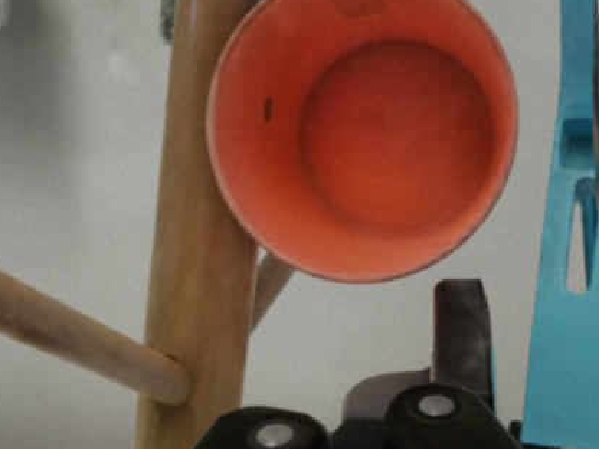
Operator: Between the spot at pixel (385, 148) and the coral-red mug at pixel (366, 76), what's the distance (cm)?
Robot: 1.6 cm
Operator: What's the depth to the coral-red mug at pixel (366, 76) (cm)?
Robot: 23.2 cm
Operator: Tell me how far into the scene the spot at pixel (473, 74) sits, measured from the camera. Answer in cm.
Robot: 22.5 cm
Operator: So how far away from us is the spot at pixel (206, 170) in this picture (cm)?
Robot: 21.8 cm
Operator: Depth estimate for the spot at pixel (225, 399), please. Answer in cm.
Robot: 23.1 cm
